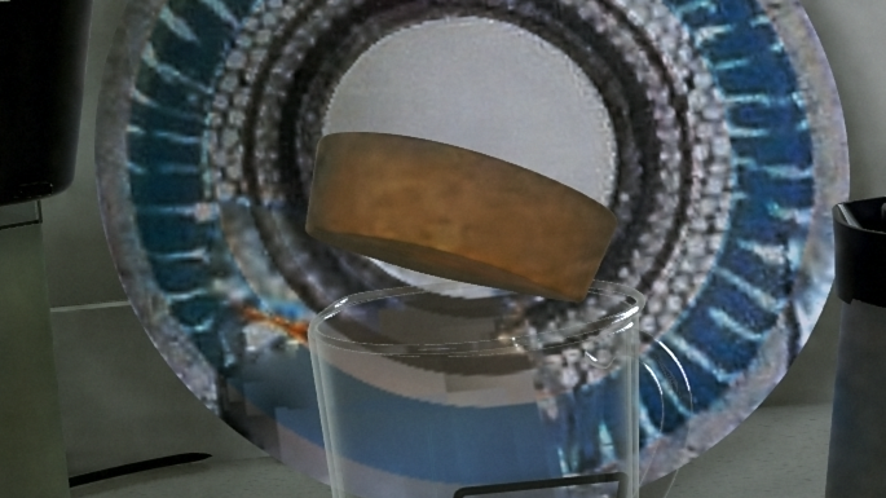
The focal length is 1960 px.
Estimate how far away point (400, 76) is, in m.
1.134
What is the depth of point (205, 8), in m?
1.134
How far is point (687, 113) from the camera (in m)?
1.130
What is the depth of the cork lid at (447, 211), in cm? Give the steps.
Real size ≈ 10.2 cm
Edges: (313, 178), (605, 251)
Apparent size = √((605 - 313)² + (251 - 178)²) = 301 px
Distance = focal length × real size / apparent size = 1960 × 10.2 / 301 = 66.4 cm
